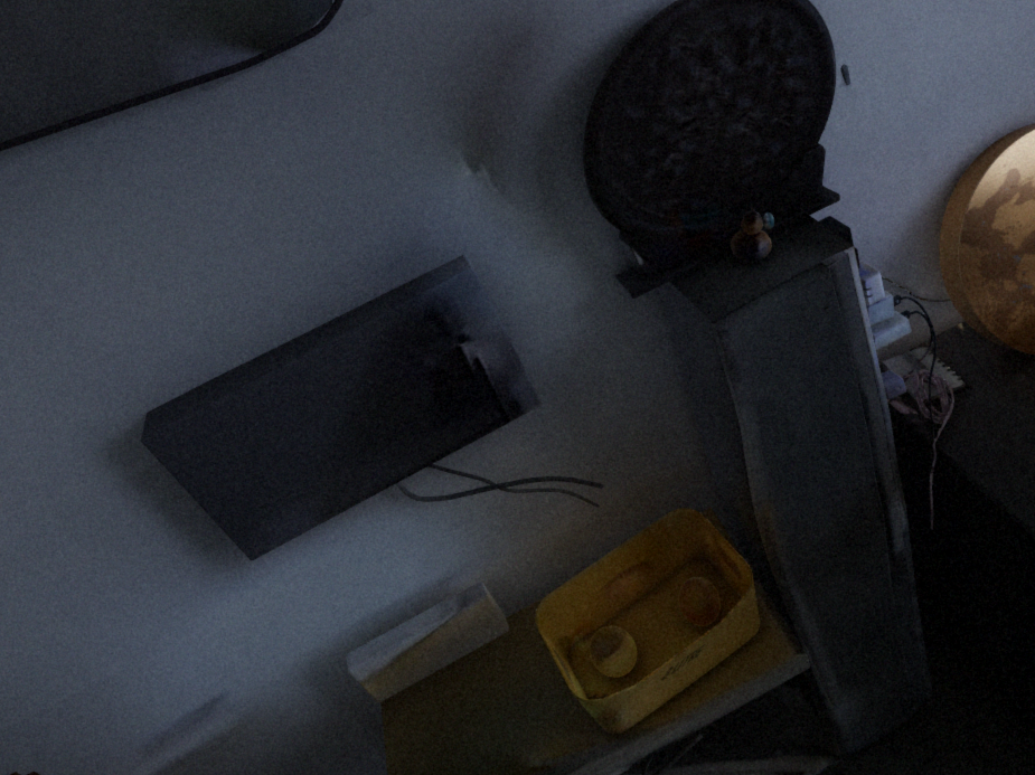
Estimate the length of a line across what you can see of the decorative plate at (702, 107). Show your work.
True size ≈ 34.5 cm
Edges: (586, 182), (835, 63)
Size in the image = √((835 - 586)² + (182 - 63)²) = 276 px
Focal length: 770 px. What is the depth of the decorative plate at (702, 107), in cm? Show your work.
Depth = focal length · true size / size in the image = 770 · 34.5 / 276 = 96.2 cm
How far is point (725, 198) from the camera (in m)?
1.01
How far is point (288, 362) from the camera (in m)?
0.96
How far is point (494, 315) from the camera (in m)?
1.02
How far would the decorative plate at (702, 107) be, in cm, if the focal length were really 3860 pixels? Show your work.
Depth = focal length · true size / size in the image = 3860 · 34.5 / 276 = 482.5 cm
